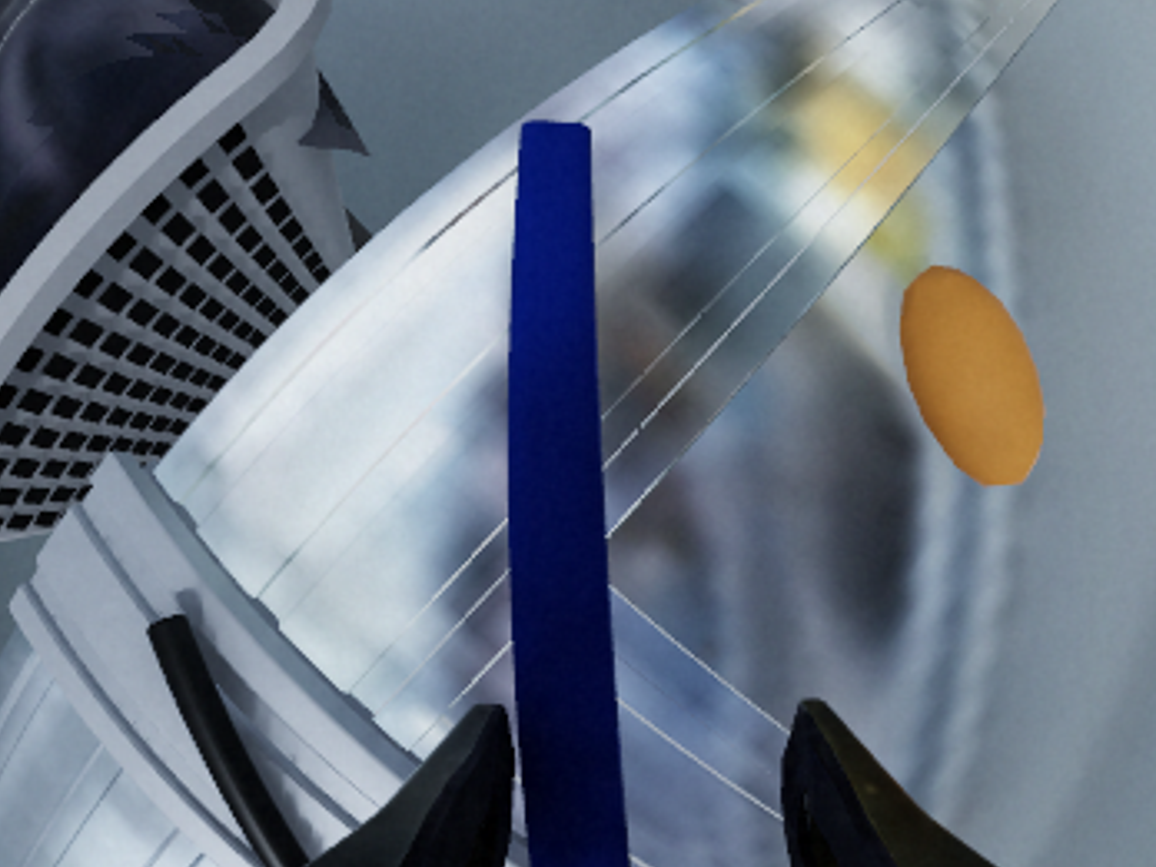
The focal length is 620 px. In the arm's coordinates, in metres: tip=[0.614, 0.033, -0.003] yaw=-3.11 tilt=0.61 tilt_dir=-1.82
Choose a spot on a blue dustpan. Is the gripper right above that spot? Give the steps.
Blue dustpan: pixel (556, 470)
Spot straight below the gripper: (612, 681)
Offset right in the image ~ -0.014 m
Offset up in the image ~ 0.045 m
Image right, in the arm's axes = (cos(yaw), sin(yaw)) = (cos(-3.11), sin(-3.11)) = (-1.000, -0.032)
Image up, in the arm's axes = (-sin(yaw), cos(yaw)) = (0.032, -1.000)
Move = offset right * image right + offset up * image up = -0.014 * (-1.000, -0.032) + 0.045 * (0.032, -1.000) = (0.015, -0.045) m
Target = tip + move = (0.614, 0.033) + (0.015, -0.045) = (0.629, -0.012) m
Distance to move = sqrt(0.015**2 + (-0.045)**2) = 0.047 m
Lined up (within 0.02 m)? 0.047 >= 0.02, so no
